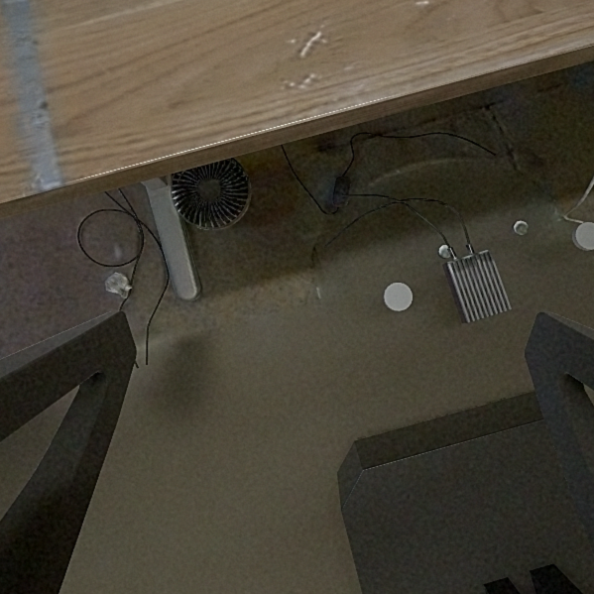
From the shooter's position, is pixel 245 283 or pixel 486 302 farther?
pixel 245 283

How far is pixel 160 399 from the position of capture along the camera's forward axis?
1139 mm

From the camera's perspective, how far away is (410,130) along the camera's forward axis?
114.8 centimetres

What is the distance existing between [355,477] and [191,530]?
1.653 feet

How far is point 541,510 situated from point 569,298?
556 millimetres

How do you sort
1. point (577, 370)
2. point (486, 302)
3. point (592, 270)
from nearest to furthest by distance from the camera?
point (577, 370), point (486, 302), point (592, 270)

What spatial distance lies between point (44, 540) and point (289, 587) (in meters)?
1.213

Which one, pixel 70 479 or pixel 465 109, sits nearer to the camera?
pixel 70 479

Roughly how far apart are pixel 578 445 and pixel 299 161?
1156 mm

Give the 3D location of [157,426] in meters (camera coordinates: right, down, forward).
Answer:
(-0.361, 0.334, 1.135)

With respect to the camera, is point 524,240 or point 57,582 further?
point 524,240

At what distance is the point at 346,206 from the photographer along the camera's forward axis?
1144 millimetres

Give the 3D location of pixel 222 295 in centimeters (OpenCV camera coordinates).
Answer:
(-20.0, -0.9, 114.8)

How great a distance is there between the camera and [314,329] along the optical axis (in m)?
1.127

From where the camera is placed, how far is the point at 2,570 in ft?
0.259

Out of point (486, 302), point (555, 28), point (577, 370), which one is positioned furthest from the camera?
point (486, 302)

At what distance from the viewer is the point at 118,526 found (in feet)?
3.687

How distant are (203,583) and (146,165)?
45.41 inches

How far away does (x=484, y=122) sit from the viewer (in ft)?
3.729

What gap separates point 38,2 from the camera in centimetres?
28.8

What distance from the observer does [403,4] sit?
0.273 meters

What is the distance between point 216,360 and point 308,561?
55.3 cm

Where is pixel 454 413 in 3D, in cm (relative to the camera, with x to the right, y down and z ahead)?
(41.5, 30.1, 109.0)
